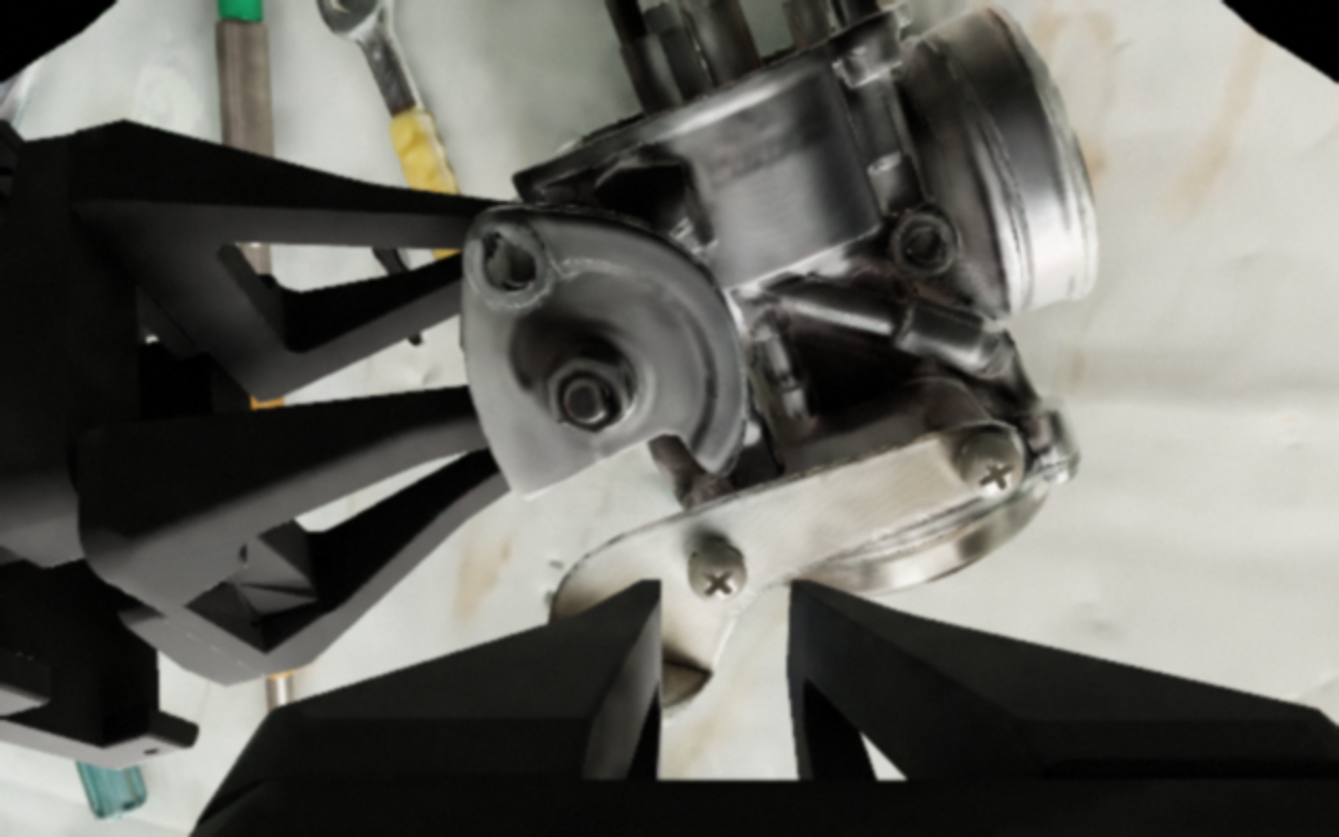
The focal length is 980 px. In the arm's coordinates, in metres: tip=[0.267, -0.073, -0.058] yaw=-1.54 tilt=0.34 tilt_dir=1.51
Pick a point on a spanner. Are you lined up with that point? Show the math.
Spanner: at (438, 172)
Going straight down, the gripper lands at: (759, 567)
Gap right in the image ≈ -0.100 m
Gap up in the image ≈ 0.053 m
Image right, in the arm's axes = (cos(yaw), sin(yaw)) = (cos(-1.54), sin(-1.54)) = (0.031, -1.000)
Image up, in the arm's axes = (-sin(yaw), cos(yaw)) = (1.000, 0.031)
Move = gap right × image right + gap up × image up = -0.100 × (0.031, -1.000) + 0.053 × (1.000, 0.031) = (0.050, 0.102) m
New position = tip + move = (0.267, -0.073) + (0.050, 0.102) = (0.317, 0.029) m
Length of the move = √(0.050² + 0.102²) = 0.114 m
Lined up (within 0.02 m)? 0.114 ≥ 0.02, so no
